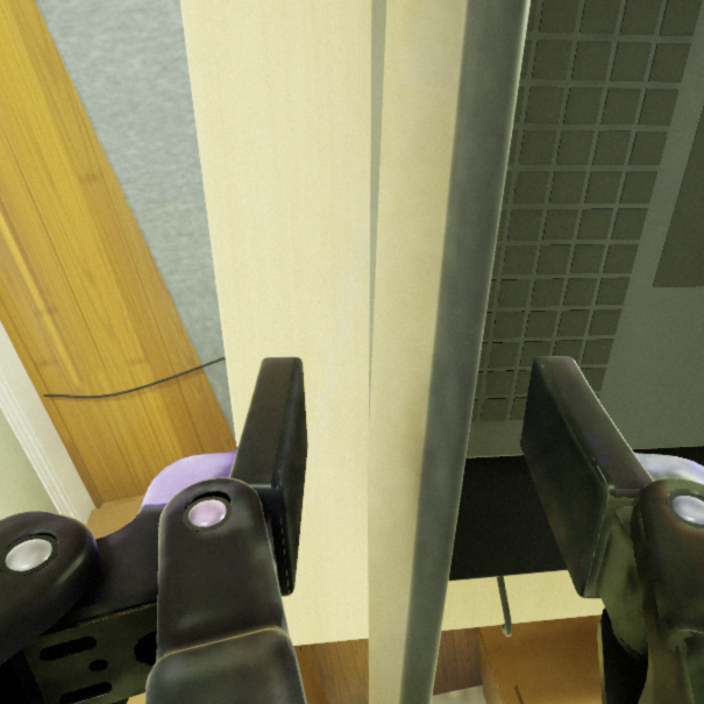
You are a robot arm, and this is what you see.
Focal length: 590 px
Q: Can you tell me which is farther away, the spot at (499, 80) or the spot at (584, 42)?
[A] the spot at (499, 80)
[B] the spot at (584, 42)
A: [B] the spot at (584, 42)
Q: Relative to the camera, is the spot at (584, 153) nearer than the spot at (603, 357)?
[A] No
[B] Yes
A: [B] Yes
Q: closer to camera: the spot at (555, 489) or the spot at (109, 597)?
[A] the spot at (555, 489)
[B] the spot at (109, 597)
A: [B] the spot at (109, 597)
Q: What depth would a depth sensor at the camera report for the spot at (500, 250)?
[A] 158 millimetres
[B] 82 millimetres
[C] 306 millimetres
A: [C] 306 millimetres
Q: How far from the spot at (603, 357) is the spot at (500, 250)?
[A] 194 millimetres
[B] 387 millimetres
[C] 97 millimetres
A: [C] 97 millimetres
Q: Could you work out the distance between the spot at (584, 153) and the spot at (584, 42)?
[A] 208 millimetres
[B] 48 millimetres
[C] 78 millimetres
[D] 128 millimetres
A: [B] 48 millimetres
